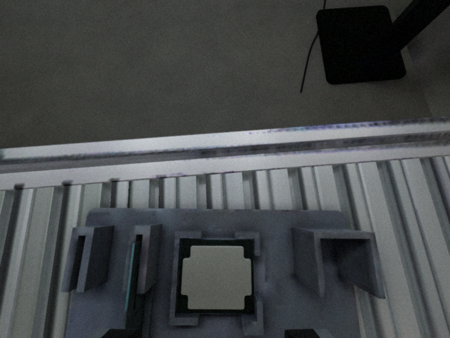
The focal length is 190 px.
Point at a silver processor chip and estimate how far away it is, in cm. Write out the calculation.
Pixel: (220, 264)
Opposite edges: (179, 276), (253, 276)
Span in the image = 253 - 179 = 74 px
Physical span ~ 5.3 cm
Distance = focal length * physical span / span in the image = 190 * 5.3 / 74 = 13.6 cm
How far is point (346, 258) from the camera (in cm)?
13.6
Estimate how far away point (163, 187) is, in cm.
16.5
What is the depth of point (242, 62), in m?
1.174
